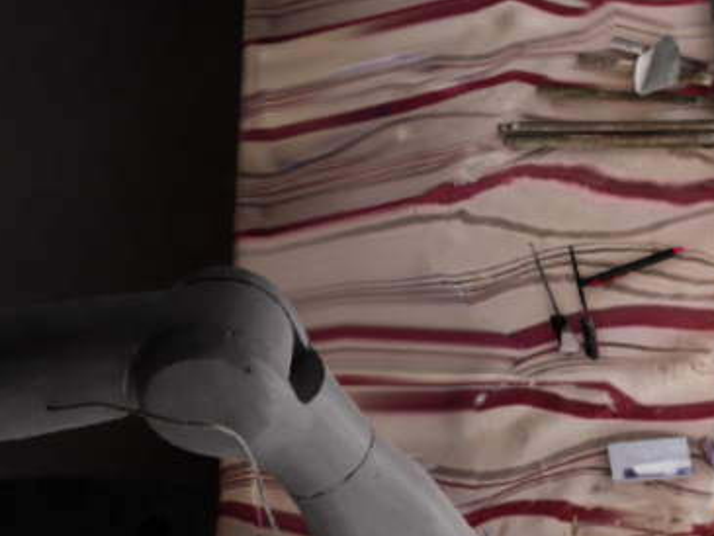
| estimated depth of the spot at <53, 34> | 2.40 metres |
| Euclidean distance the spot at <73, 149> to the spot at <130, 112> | 0.14 metres |
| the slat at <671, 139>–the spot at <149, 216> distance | 1.24 metres |
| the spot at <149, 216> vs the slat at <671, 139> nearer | The slat at <671, 139> |
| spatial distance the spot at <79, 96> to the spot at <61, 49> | 0.13 metres |
